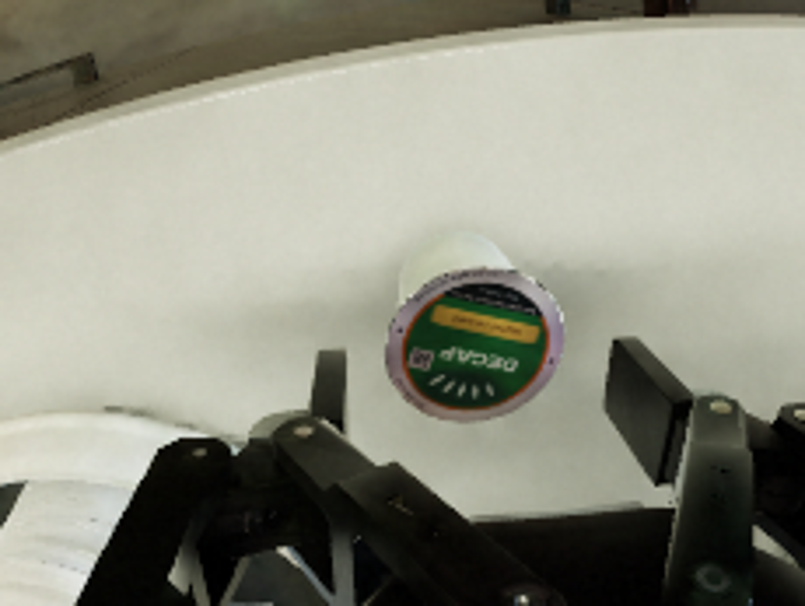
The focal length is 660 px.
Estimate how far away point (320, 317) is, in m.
0.23
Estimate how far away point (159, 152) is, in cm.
19.3
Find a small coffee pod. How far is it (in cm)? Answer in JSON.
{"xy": [449, 306], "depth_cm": 17.2}
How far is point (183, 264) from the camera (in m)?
0.21
